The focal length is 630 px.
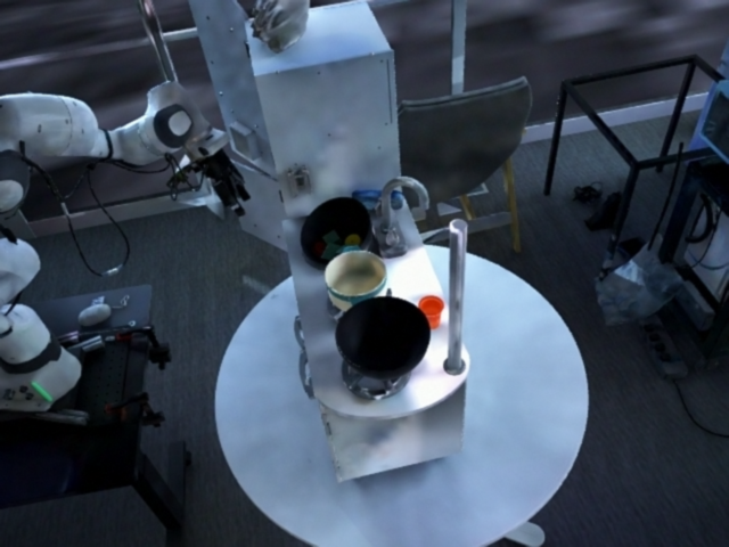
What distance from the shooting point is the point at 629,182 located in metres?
2.411

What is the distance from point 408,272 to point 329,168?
303 millimetres

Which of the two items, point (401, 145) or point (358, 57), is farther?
point (401, 145)

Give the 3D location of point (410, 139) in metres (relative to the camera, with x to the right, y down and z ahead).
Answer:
(0.169, -0.491, 2.306)

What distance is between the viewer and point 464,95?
220.5 cm

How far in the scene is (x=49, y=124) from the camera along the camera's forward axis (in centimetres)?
109.9

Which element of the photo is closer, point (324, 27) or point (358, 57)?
point (358, 57)

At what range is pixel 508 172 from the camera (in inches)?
112.79

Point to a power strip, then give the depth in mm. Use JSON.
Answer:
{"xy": [652, 336], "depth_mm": 2532}

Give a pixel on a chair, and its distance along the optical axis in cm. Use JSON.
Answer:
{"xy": [461, 133], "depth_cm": 234.0}

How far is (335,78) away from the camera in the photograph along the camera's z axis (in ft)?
4.171

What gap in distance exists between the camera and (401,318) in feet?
3.939

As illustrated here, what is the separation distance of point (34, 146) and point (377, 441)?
0.878 m

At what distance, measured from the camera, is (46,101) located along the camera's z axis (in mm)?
1106

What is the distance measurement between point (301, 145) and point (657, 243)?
178.7 cm

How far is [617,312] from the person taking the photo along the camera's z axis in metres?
2.701

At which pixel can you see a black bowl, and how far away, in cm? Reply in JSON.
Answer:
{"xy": [378, 323], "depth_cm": 121.1}

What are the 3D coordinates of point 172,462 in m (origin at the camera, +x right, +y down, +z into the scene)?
(-0.698, 0.685, 2.283)

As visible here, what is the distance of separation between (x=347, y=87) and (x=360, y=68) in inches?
1.80

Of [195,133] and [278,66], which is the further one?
[195,133]
